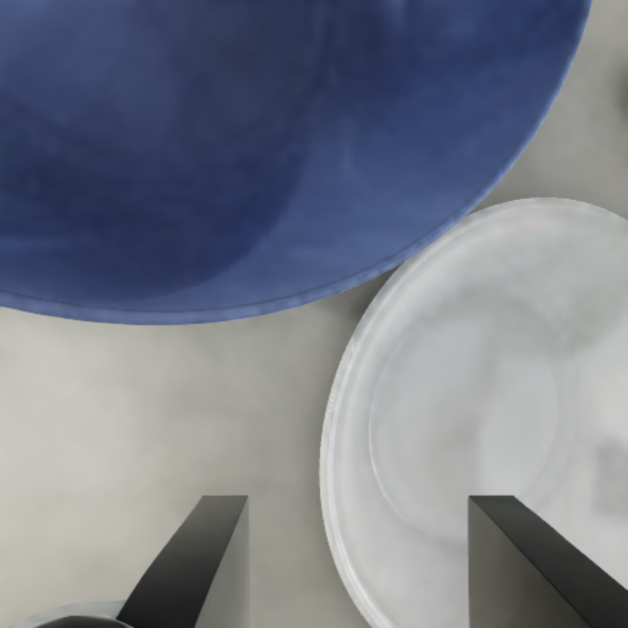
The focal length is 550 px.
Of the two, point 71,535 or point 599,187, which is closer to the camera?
point 71,535

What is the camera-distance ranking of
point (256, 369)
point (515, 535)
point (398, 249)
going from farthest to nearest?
point (256, 369) → point (398, 249) → point (515, 535)

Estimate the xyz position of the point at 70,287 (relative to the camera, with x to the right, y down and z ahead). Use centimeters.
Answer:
(-4.1, -0.4, 9.4)

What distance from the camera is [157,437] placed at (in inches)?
5.98

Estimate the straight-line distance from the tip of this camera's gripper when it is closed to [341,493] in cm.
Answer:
5.6

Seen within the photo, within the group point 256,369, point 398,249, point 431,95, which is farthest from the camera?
point 256,369

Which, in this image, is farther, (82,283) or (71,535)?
(71,535)

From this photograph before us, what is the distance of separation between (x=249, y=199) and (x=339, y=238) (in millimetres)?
36

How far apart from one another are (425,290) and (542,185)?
0.218ft

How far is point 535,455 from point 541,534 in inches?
5.56

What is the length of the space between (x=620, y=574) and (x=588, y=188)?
0.130 metres

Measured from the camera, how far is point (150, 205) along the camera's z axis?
0.139 meters

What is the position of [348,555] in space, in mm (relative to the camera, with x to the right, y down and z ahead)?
(9, 59, 137)

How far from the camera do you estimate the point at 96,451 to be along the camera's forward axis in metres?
0.147

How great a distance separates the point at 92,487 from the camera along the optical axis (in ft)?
0.482

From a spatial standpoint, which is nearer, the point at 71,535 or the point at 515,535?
the point at 515,535

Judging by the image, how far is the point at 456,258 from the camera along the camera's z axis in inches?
6.04

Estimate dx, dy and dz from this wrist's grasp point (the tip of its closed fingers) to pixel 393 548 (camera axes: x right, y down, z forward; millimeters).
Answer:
(17, 33, 83)

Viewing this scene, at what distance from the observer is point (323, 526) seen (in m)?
0.171

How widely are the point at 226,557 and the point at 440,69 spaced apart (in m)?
0.126

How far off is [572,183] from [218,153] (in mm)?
125

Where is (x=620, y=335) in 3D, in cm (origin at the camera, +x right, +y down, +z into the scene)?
(10.2, 0.7, 18.6)

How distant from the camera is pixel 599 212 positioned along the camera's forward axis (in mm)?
156

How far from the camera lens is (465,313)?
179 millimetres

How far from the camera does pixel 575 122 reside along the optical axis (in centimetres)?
19.4

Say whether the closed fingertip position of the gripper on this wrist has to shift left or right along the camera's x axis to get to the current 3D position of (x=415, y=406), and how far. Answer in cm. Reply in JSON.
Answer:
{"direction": "right", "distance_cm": 2.6}

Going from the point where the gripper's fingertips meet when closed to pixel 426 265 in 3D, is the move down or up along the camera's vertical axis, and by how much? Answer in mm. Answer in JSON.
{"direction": "up", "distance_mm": 49}
